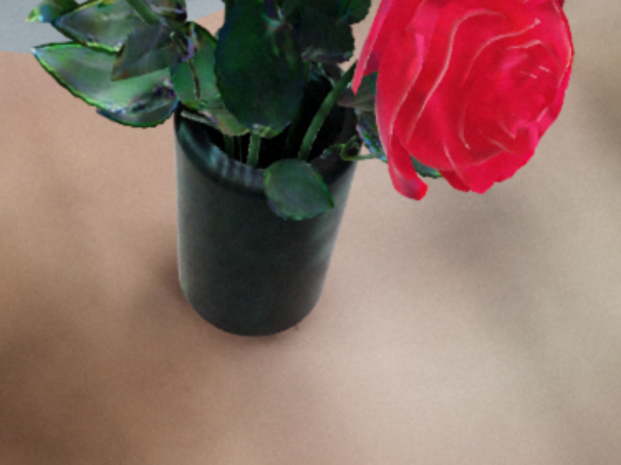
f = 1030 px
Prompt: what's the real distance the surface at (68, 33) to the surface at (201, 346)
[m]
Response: About 0.271 m.

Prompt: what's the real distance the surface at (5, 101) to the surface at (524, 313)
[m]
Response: About 0.380 m.

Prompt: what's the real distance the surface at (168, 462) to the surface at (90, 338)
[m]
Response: About 0.093 m.

